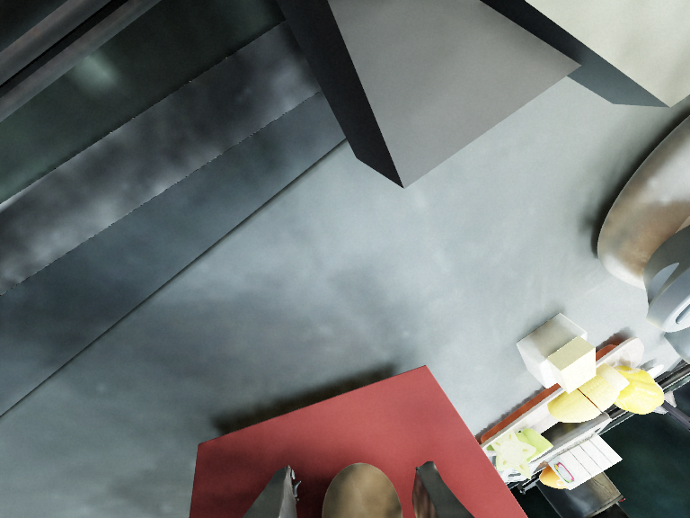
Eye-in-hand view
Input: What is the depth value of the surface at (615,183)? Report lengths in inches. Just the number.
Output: 4.8
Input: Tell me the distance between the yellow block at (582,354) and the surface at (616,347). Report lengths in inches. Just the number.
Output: 6.3
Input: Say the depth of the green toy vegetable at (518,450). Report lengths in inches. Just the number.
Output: 11.7
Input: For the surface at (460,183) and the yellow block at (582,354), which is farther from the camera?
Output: yellow block at (582,354)
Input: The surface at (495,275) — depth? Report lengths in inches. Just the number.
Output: 5.1
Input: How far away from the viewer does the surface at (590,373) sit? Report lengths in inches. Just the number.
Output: 7.5
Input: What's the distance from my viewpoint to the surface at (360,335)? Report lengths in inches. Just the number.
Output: 4.8
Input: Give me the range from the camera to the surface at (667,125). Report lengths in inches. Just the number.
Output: 4.3
